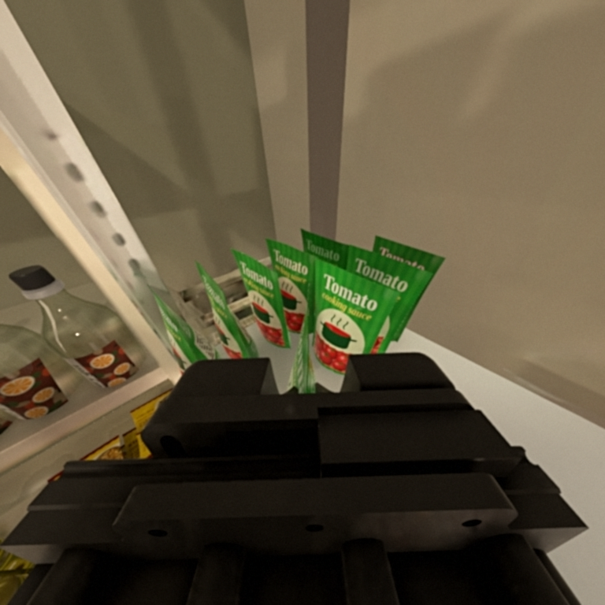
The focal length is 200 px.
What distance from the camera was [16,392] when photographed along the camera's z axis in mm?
242

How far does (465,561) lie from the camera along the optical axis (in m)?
0.030

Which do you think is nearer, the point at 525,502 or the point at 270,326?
the point at 525,502

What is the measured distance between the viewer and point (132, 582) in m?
0.029

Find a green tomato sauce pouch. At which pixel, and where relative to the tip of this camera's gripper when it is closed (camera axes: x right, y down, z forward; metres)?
[302, 361], offset (-0.003, -0.028, -0.028)

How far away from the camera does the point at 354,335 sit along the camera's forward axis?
0.256 meters

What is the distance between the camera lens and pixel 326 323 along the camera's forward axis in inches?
10.91

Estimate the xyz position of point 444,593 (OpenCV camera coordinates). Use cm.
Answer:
(1.9, 4.0, 2.7)

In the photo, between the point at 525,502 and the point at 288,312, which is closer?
the point at 525,502

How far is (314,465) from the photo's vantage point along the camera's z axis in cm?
3.5

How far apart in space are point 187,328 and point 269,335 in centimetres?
12.7

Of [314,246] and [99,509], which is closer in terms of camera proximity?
[99,509]

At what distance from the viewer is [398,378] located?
4.2 cm

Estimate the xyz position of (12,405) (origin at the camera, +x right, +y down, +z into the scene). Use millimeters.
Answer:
(-352, 125, 246)

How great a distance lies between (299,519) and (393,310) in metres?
0.271

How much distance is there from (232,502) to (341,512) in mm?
13

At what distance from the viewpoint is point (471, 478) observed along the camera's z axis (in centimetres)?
2.6

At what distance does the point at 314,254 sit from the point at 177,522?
1.173 ft

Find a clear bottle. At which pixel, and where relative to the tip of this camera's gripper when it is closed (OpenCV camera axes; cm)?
(109,352), offset (-26.4, 0.3, 12.0)
